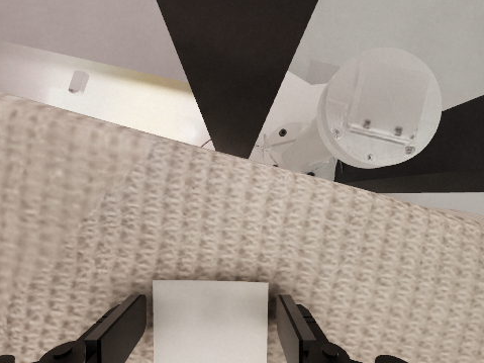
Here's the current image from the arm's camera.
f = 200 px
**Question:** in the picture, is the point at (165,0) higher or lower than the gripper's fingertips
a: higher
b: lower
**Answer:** a

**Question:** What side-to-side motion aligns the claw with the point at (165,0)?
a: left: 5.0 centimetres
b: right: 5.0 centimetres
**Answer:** a

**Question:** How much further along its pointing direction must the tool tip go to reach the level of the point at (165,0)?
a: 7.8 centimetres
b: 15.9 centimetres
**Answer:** a

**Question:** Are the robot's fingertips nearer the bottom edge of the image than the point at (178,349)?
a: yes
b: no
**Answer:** b

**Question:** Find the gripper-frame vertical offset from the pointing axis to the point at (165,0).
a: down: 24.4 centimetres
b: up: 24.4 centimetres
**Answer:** b

